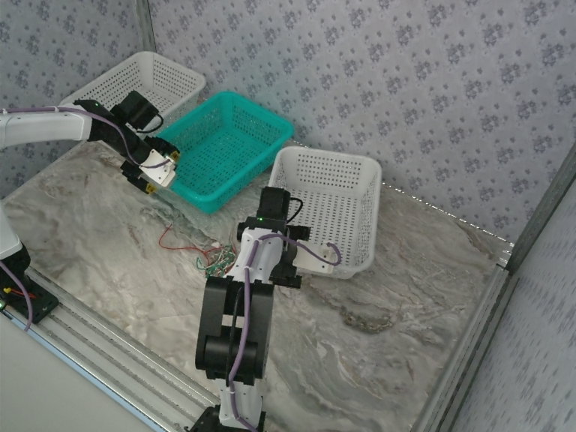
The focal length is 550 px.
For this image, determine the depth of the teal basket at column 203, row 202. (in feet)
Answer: ~4ft
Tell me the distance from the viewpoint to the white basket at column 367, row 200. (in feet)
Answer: ~4ft
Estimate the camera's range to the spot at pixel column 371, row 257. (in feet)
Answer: ~4ft
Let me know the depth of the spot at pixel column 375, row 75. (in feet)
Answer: ~4ft
